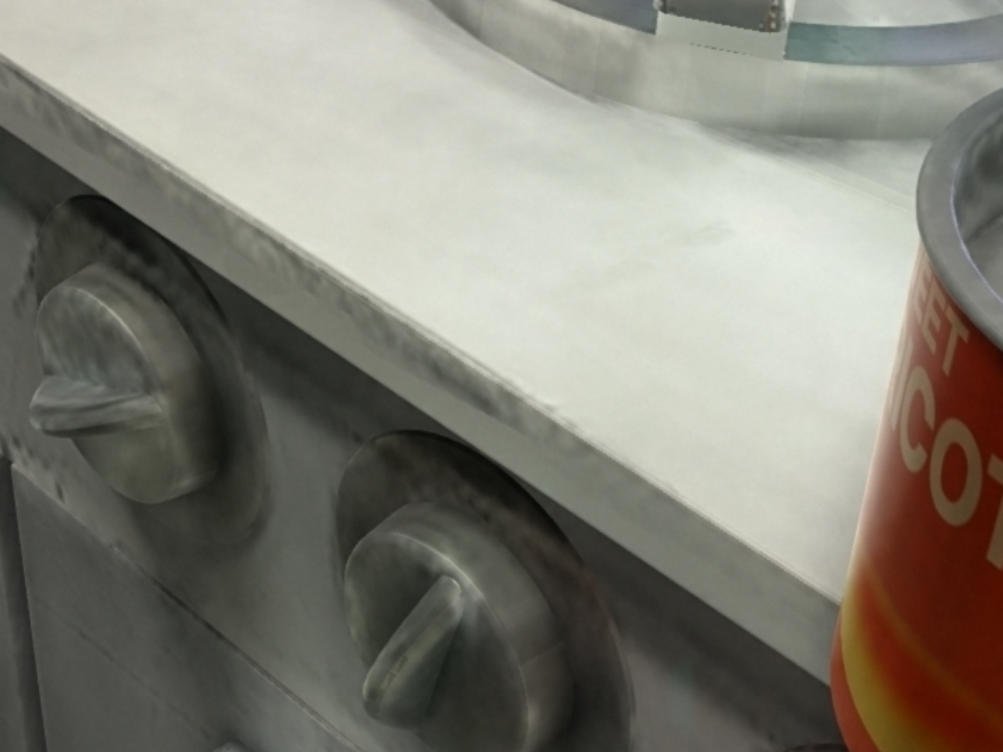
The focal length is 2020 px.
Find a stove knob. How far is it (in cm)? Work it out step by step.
Position in the image: (116, 350)
Edges: (50, 290), (186, 494)
Size in pixels = √((186 - 50)² + (494 - 290)²) = 245 px
Real size ≈ 3.7 cm
Distance = focal length · real size / size in pixels = 2020 · 3.7 / 245 = 30.5 cm
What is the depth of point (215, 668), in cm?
34.3
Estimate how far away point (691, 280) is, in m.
0.26
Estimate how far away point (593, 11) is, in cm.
29.6
